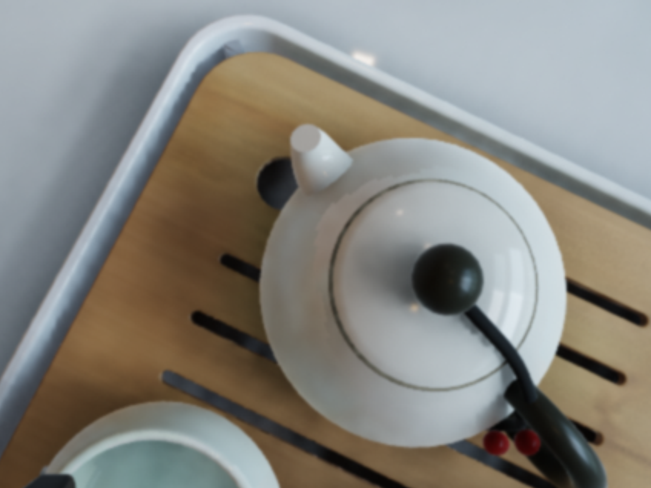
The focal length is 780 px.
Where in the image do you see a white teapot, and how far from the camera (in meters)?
[404,424], 0.191 meters

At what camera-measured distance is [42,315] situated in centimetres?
23.0

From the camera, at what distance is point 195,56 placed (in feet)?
0.80

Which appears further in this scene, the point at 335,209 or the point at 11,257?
the point at 11,257

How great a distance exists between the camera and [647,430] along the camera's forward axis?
0.785 ft

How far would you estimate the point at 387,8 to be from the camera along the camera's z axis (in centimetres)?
27.2

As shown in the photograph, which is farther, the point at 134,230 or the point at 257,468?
the point at 134,230

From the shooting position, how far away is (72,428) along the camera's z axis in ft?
0.75

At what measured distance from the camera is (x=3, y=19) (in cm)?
26.3

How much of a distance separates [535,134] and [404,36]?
0.06m

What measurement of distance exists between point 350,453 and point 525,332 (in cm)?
7.6

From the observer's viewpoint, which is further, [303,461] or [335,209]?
[303,461]

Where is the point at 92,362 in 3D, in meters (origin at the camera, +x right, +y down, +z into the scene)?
(-0.068, 0.035, 0.231)

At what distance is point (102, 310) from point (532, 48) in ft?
0.56

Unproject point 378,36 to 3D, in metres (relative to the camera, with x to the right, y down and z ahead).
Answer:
(0.019, -0.074, 0.271)

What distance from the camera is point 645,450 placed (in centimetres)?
23.9

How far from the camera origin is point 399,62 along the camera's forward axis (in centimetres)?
27.0

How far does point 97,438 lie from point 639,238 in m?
0.17
